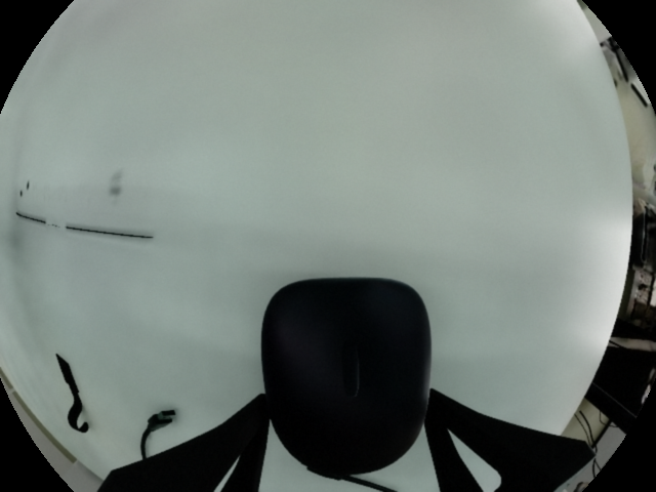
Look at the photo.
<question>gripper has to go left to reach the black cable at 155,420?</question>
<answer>Yes</answer>
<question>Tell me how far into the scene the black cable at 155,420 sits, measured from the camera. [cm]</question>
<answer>The black cable at 155,420 sits about 12.0 cm away.</answer>
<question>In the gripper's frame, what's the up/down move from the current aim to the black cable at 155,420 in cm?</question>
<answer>6.9 cm down relative to the gripper axis.</answer>
